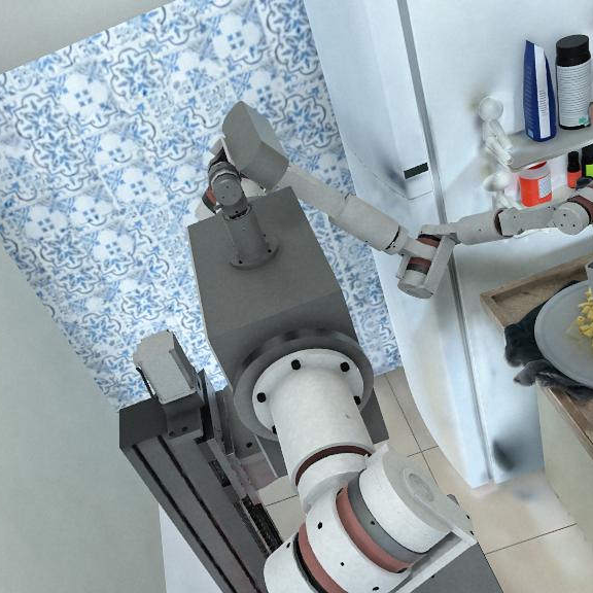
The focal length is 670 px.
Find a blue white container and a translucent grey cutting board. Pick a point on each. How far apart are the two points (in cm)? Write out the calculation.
Blue white container: at (535, 118), depth ~ 129.9 cm
Translucent grey cutting board: at (559, 346), depth ~ 134.7 cm
Difference across the image ~ 45.0 cm
Depth difference = 134.7 - 129.9 = 4.8 cm
Total distance = sqrt(difference across the image**2 + depth difference**2) = sqrt(45.0**2 + 4.8**2) = 45.3 cm
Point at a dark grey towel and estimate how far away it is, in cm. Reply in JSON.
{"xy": [522, 347], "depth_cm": 135.6}
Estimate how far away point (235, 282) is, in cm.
83.5
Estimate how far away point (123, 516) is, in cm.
128.5
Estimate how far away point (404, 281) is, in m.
1.262
